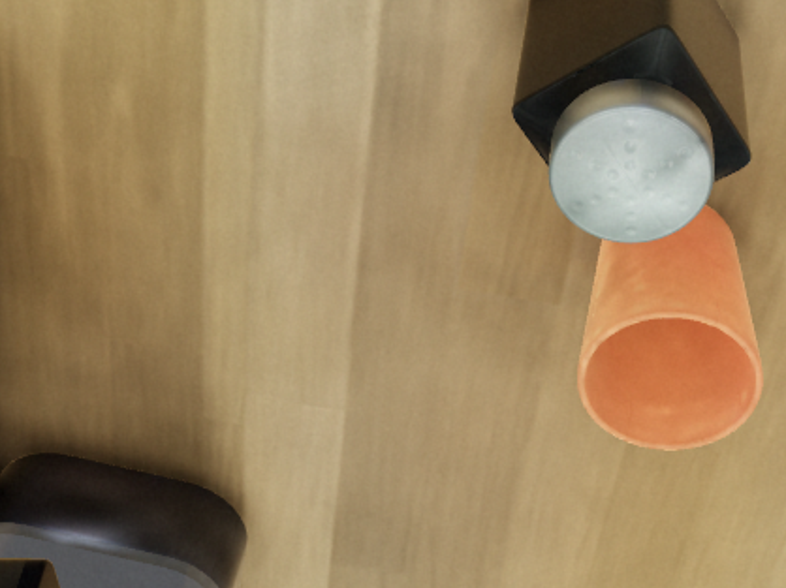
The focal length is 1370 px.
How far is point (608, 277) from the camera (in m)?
0.314
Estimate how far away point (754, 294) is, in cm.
34.9
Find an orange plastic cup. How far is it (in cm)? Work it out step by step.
Pixel: (674, 310)
Edges: (581, 352), (750, 315)
Apparent size = sqrt((750 - 581)^2 + (352 - 315)^2) = 173 px
True size ≈ 3.8 cm
Depth = focal length * true size / apparent size = 1370 * 3.8 / 173 = 30.1 cm
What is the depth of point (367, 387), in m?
0.384
